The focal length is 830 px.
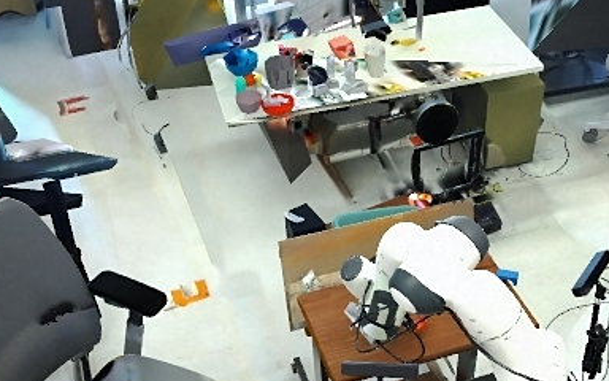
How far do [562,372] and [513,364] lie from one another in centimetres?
13.7

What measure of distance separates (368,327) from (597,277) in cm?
61.3

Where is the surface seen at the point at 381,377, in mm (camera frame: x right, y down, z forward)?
(175, 423, 1849)

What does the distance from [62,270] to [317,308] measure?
73.1 centimetres

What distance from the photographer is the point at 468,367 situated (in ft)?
8.803

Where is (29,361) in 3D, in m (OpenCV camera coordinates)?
(-0.786, 0.487, 2.337)

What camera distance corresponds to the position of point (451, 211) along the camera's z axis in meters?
2.446

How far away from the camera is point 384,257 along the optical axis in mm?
1671

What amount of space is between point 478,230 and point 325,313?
0.840 meters

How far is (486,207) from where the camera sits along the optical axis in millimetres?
3664

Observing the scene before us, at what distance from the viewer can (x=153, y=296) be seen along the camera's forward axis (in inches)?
91.03

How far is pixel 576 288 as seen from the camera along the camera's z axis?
203.2 cm

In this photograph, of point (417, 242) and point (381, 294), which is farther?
point (381, 294)

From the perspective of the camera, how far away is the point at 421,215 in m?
2.424

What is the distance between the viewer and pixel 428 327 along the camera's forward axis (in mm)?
2259

